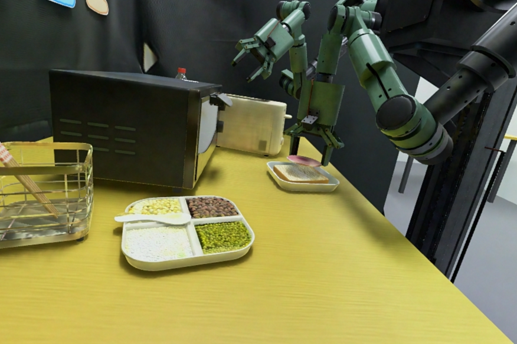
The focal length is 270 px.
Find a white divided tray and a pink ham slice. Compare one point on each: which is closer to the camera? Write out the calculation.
White divided tray: at (161, 264), depth ≈ 30.5 cm
Pink ham slice: at (314, 164), depth ≈ 64.8 cm
Comparison: 30.5 < 64.8
Closer to the camera: white divided tray
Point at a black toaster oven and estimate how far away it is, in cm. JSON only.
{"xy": [159, 123], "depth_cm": 45.8}
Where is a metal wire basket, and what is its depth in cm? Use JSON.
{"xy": [78, 217], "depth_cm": 37.9}
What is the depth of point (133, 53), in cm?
139.2
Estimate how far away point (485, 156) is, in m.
0.82
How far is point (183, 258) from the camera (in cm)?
31.3
